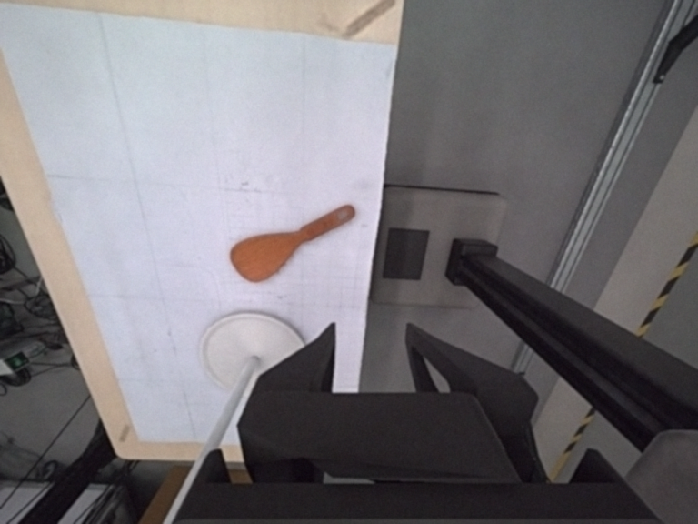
Input: What's the depth to the surface at (128, 199) (cm)? A rough figure will do. Use a full sentence.
Output: Judging by eye, the surface at (128, 199) is 37 centimetres from the camera.
Input: Is the surface at (512, 230) further back in the scene than the surface at (24, 177)? True or false?
Output: true
Input: Going by depth from the camera, is the surface at (57, 172) the nearer one relative to the surface at (142, 303)? True or false?
Output: true
